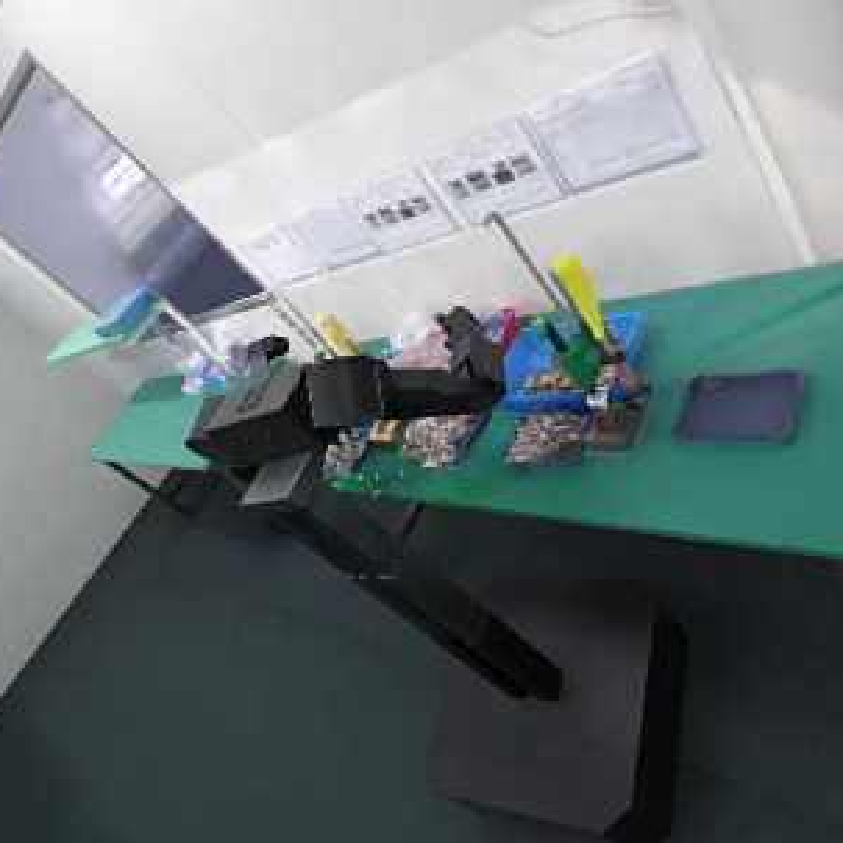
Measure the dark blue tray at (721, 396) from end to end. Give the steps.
True span ≈ 21.7 cm
Endpoints: (679, 406), (797, 406)
Span in the image = 797 - 679 = 118 px
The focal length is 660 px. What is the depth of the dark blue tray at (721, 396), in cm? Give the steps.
Depth = focal length · true span / span in the image = 660 · 21.7 / 118 = 121.4 cm
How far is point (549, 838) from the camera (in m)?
1.71
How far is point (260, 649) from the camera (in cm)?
299.3
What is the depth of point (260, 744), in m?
2.60
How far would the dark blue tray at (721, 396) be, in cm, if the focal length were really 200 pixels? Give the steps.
Depth = focal length · true span / span in the image = 200 · 21.7 / 118 = 36.8 cm
